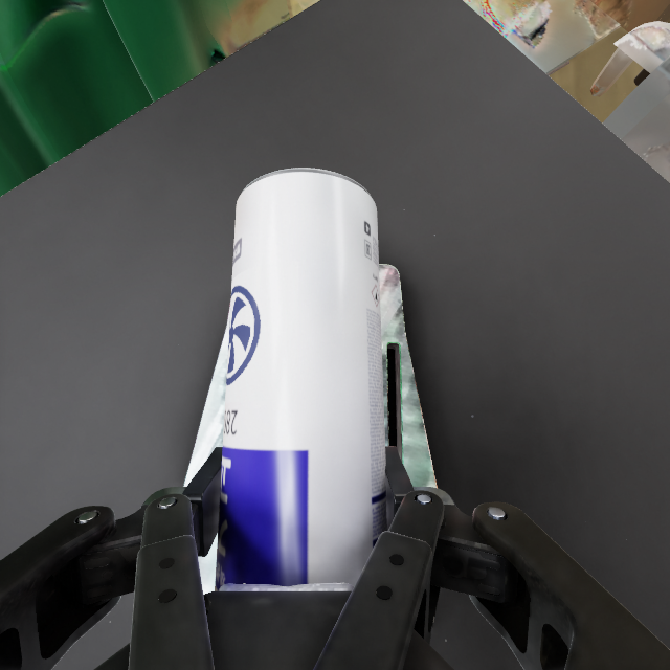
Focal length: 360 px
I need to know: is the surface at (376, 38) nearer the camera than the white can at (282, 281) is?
no
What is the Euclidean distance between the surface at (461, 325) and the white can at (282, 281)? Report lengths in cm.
20.8 centimeters
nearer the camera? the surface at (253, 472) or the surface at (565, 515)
the surface at (253, 472)
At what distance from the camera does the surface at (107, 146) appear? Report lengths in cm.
32.7 centimeters
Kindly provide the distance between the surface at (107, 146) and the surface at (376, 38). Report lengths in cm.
27.4 centimeters
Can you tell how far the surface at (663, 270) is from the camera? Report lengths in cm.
30.3 centimeters
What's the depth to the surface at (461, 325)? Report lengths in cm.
29.2 centimeters
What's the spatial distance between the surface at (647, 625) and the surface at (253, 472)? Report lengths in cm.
31.2 centimeters
